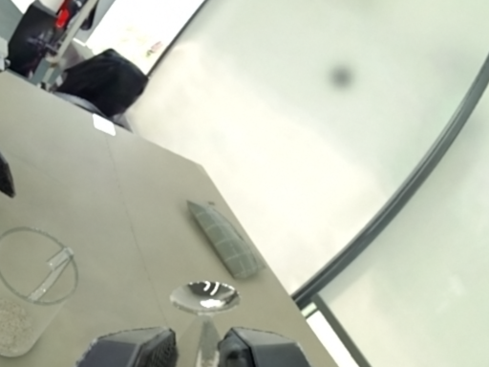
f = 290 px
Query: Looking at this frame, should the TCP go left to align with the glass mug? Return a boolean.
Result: True
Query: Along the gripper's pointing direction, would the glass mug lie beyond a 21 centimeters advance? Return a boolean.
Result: False
